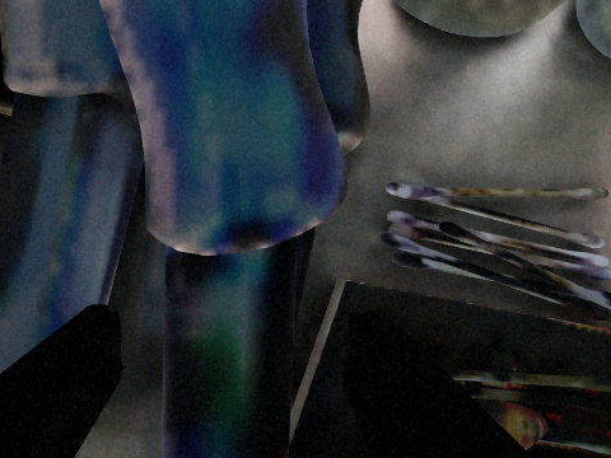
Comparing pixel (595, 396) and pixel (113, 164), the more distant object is pixel (595, 396).
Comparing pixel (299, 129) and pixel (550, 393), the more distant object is pixel (550, 393).
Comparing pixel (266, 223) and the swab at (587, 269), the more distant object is the swab at (587, 269).
